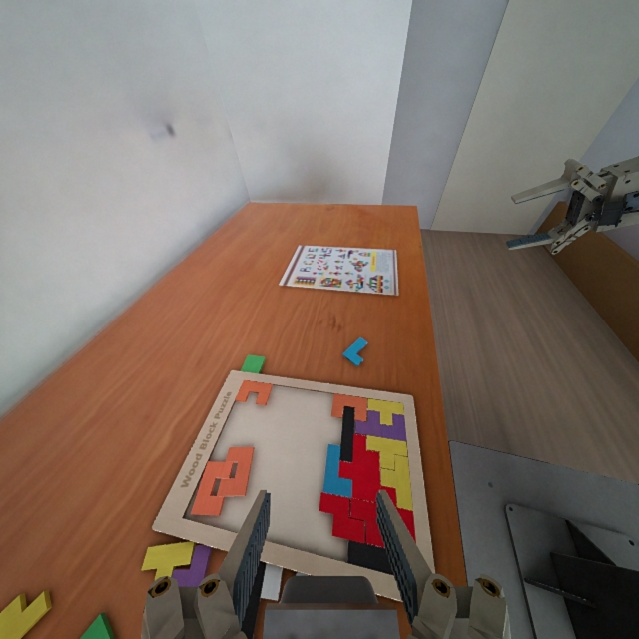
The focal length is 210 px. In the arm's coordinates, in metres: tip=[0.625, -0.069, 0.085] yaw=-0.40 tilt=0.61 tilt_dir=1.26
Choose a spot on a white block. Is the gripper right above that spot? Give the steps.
White block: at (270, 574)
Where the gripper would land: (326, 499)
Error right in the image ~ -0.052 m
Error up in the image ~ -0.051 m
Image right, in the arm's axes = (cos(yaw), sin(yaw)) = (cos(-0.40), sin(-0.40)) = (0.921, -0.389)
Image up, in the arm's axes = (-sin(yaw), cos(yaw)) = (0.389, 0.921)
Move = error right * image right + error up * image up = -0.052 * (0.921, -0.389) + (-0.051) * (0.389, 0.921) = (-0.068, -0.027) m
Goal = tip + move = (0.625, -0.069) + (-0.068, -0.027) = (0.557, -0.096) m
Length of the move = sqrt((-0.068)**2 + (-0.027)**2) = 0.073 m
Lined up (within 0.02 m)? 0.073 >= 0.02, so no
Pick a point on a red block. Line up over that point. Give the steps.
Red block: at (374, 478)
Where the gripper would land: (326, 499)
Error right in the image ~ 0.051 m
Error up in the image ~ 0.016 m
Image right, in the arm's axes = (cos(yaw), sin(yaw)) = (cos(-0.40), sin(-0.40)) = (0.921, -0.389)
Image up, in the arm's axes = (-sin(yaw), cos(yaw)) = (0.389, 0.921)
Move = error right * image right + error up * image up = 0.051 * (0.921, -0.389) + 0.016 * (0.389, 0.921) = (0.053, -0.005) m
Goal = tip + move = (0.625, -0.069) + (0.053, -0.005) = (0.678, -0.074) m
Length of the move = sqrt(0.053**2 + (-0.005)**2) = 0.053 m
Lined up before the move (within 0.02 m)? 0.053 >= 0.02, so no
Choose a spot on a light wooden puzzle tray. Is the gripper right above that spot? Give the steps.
Light wooden puzzle tray: at (276, 434)
Where the gripper would land: (326, 499)
Error right in the image ~ -0.062 m
Error up in the image ~ 0.060 m
Image right, in the arm's axes = (cos(yaw), sin(yaw)) = (cos(-0.40), sin(-0.40)) = (0.921, -0.389)
Image up, in the arm's axes = (-sin(yaw), cos(yaw)) = (0.389, 0.921)
Move = error right * image right + error up * image up = -0.062 * (0.921, -0.389) + 0.060 * (0.389, 0.921) = (-0.034, 0.079) m
Goal = tip + move = (0.625, -0.069) + (-0.034, 0.079) = (0.591, 0.010) m
Length of the move = sqrt((-0.034)**2 + 0.079**2) = 0.086 m
Lined up (within 0.02 m)? 0.086 >= 0.02, so no
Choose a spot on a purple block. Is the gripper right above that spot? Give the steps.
Purple block: at (397, 422)
Where the gripper would land: (326, 499)
Error right in the image ~ 0.089 m
Error up in the image ~ 0.072 m
Image right, in the arm's axes = (cos(yaw), sin(yaw)) = (cos(-0.40), sin(-0.40)) = (0.921, -0.389)
Image up, in the arm's axes = (-sin(yaw), cos(yaw)) = (0.389, 0.921)
Move = error right * image right + error up * image up = 0.089 * (0.921, -0.389) + 0.072 * (0.389, 0.921) = (0.110, 0.032) m
Goal = tip + move = (0.625, -0.069) + (0.110, 0.032) = (0.735, -0.037) m
Length of the move = sqrt(0.110**2 + 0.032**2) = 0.115 m
Lined up (within 0.02 m)? 0.115 >= 0.02, so no
